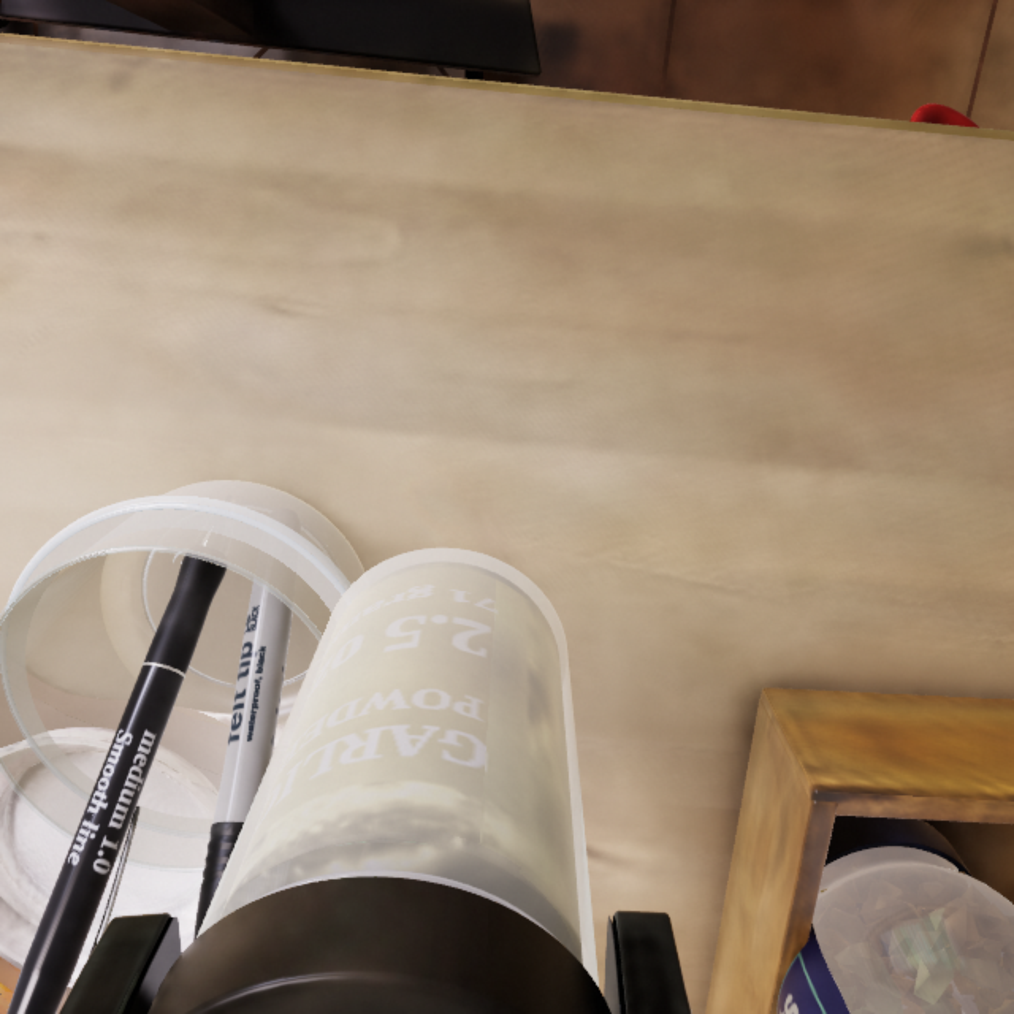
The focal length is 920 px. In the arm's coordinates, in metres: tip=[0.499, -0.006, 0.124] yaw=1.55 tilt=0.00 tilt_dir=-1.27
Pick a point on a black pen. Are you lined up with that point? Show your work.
Black pen: at (192, 594)
Spot straight below the gripper: (440, 655)
Gap right in the image ≈ -0.070 m
Gap up in the image ≈ -0.011 m (measured in the arm's xy plane; from this camera angle, the point appears above the landing spot)
Image right, in the arm's axes = (cos(yaw), sin(yaw)) = (cos(1.55), sin(1.55)) = (0.021, 1.000)
Image up, in the arm's axes = (-sin(yaw), cos(yaw)) = (-1.000, 0.021)
Move = gap right * image right + gap up * image up = -0.070 * (0.021, 1.000) + (-0.011) * (-1.000, 0.021) = (0.010, -0.070) m
New position = tip + move = (0.499, -0.006) + (0.010, -0.070) = (0.509, -0.076) m
Distance to move = sqrt(0.010^2 + (-0.070)^2) = 0.071 m
Lined up (within 0.02 m)? 0.071 >= 0.02, so no
